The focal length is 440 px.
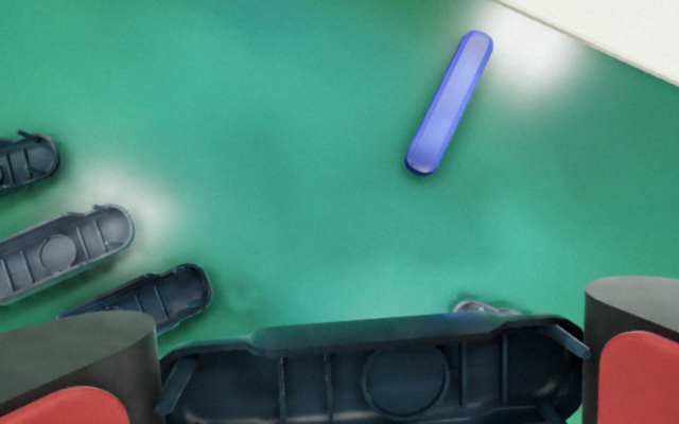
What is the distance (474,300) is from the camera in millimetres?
206

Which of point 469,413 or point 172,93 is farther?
point 172,93

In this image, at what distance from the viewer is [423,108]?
9.01 inches

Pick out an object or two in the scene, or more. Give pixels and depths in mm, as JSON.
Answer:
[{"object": "dark housing", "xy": [37, 259], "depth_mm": 217}]

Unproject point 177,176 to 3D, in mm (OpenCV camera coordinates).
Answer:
(-83, -18, 225)

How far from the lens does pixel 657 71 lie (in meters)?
0.23

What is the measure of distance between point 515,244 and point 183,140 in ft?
0.58

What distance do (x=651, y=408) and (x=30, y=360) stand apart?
9.3cm

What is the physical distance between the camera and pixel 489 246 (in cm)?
21.8

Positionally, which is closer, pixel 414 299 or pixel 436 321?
pixel 436 321

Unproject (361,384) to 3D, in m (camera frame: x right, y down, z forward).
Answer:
(0.005, 0.037, 0.094)

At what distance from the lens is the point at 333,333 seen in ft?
0.27

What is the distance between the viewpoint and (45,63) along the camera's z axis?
23.5 cm

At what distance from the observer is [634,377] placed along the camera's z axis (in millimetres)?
68

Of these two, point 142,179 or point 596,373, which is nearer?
point 596,373

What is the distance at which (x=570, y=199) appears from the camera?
221mm

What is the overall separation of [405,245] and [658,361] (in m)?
0.15

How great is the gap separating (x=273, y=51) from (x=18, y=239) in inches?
6.15
